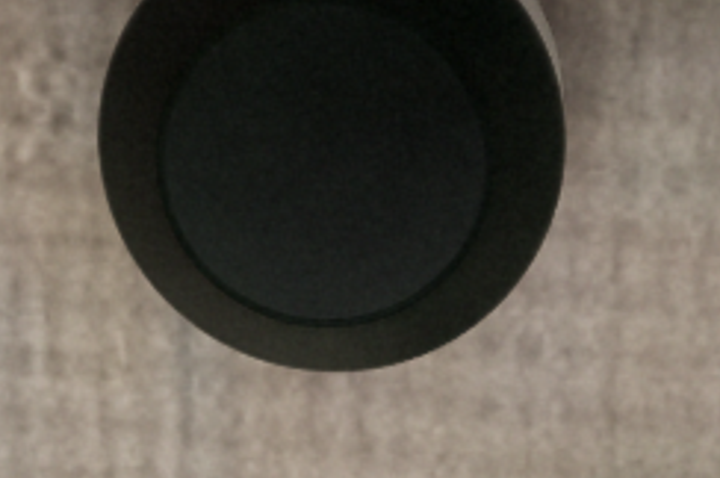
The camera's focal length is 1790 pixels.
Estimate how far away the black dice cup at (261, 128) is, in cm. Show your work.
True size ≈ 6.9 cm
Edge pixels: (98, 128), (565, 128)
Size in the image = 565 - 98 = 467 px
Depth = focal length · true size / size in the image = 1790 · 6.9 / 467 = 26.4 cm
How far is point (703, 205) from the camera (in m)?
0.321
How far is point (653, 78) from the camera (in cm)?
31.5
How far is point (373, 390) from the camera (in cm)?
33.1
